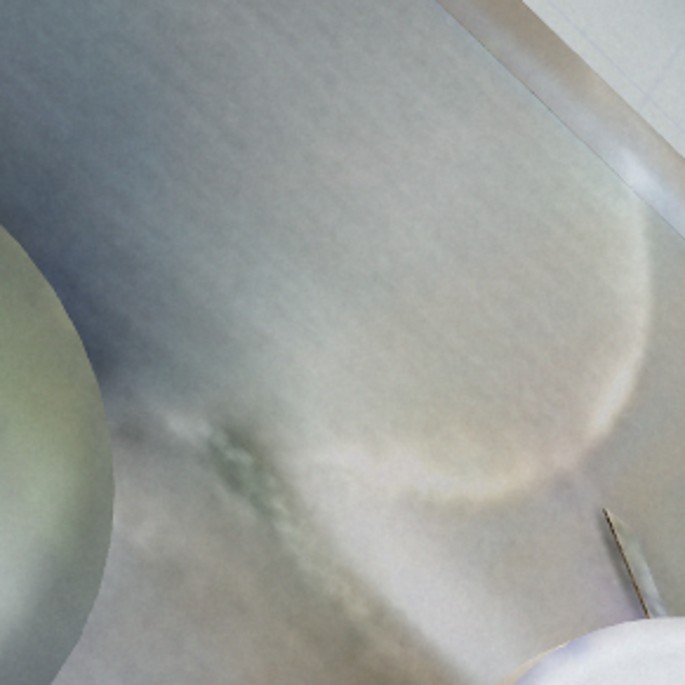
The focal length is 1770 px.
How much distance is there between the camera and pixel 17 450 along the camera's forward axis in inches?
12.17

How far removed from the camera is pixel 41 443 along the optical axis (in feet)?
1.025

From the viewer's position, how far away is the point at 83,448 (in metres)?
0.317

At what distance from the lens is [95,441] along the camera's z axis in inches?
12.59

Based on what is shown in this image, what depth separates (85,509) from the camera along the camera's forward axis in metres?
0.312
